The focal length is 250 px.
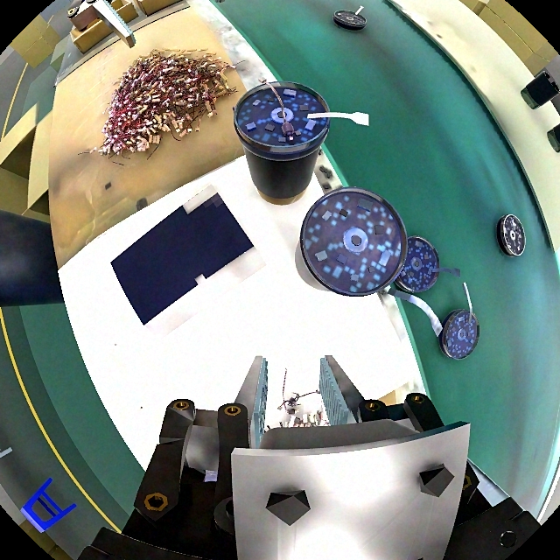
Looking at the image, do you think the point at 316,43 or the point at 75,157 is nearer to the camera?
the point at 75,157

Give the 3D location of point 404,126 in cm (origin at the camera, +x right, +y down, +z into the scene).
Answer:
(18.0, -22.1, 27.7)

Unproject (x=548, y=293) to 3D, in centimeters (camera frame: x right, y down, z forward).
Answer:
(50.9, 2.6, 26.9)

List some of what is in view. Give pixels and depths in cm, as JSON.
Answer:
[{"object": "dark rectangular panel", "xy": [164, 262], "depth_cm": 23.9}]

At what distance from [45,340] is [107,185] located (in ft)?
4.91

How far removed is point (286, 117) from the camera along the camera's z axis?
141 mm

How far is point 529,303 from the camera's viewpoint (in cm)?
26.9

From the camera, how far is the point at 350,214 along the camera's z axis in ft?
0.46

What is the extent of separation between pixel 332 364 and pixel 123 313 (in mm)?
247

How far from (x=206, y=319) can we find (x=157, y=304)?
56 mm

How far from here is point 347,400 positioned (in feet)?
0.31

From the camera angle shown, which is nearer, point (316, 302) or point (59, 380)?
point (316, 302)

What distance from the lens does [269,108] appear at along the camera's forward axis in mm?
143

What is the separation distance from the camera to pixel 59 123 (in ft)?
0.87

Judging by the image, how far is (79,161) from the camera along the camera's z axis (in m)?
0.26

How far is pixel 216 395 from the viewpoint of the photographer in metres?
0.25

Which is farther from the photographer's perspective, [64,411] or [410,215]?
[64,411]

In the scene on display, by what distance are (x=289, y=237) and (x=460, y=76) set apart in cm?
51.6
